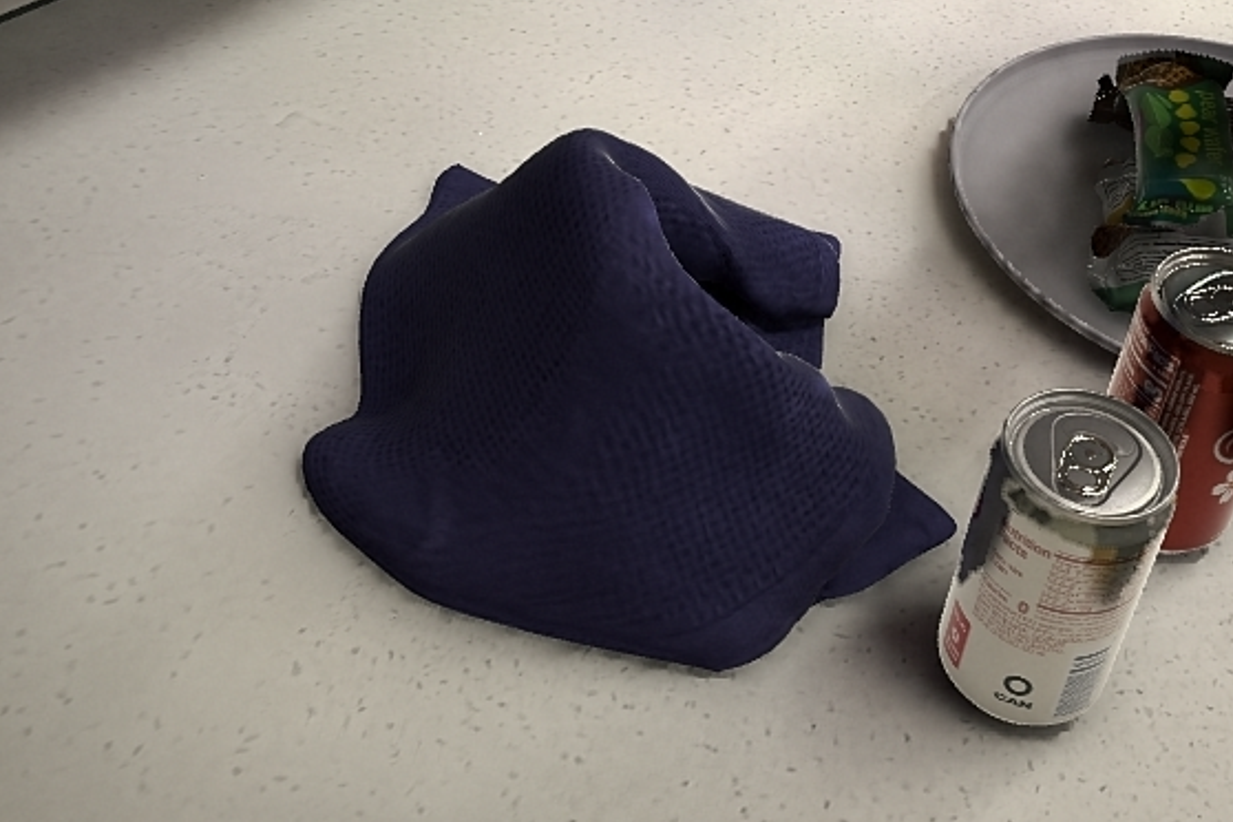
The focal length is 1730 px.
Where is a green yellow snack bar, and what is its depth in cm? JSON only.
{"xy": [1192, 140], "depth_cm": 76.1}
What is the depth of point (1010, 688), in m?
0.544
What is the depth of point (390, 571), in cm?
57.4
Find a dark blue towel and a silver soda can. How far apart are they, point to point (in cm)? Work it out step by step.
Dark blue towel: at (628, 330), depth ≈ 52.9 cm
Silver soda can: at (1028, 661), depth ≈ 53.4 cm
Offset across the image ≈ 16.1 cm
Depth offset = 53.4 - 52.9 = 0.5 cm
Distance = √(offset across the image² + depth offset²) = √(16.1² + 0.5²) = 16.1 cm
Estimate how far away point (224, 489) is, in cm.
59.6
